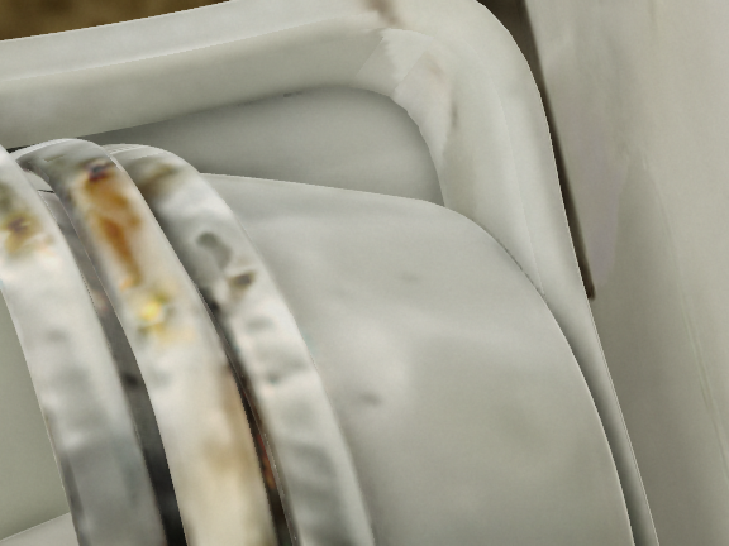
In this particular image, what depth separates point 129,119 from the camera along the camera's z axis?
23.69 inches

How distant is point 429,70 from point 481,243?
38mm

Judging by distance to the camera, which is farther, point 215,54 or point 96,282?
point 215,54

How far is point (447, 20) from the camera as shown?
585 mm

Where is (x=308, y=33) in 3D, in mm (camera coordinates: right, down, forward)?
(-10, -42, 584)

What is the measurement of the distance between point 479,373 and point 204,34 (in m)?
0.081

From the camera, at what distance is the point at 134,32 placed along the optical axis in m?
0.577

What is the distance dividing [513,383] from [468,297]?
0.74 inches

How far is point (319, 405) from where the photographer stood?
0.519 meters

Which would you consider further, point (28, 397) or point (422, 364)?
point (28, 397)

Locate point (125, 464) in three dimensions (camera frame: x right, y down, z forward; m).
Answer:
(-0.037, 0.030, 0.510)

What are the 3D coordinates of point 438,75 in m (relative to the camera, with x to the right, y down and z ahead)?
(0.013, -0.036, 0.597)

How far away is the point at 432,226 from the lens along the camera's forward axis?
580 millimetres

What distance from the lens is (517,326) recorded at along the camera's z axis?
0.561m

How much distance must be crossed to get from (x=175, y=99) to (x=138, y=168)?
0.035 metres

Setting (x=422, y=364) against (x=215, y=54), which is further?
(x=215, y=54)

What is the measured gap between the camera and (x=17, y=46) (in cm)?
57.3

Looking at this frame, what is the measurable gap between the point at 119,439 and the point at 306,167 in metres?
0.112

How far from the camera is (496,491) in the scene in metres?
0.538

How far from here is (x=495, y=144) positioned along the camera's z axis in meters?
0.583

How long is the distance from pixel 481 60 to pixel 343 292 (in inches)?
2.36
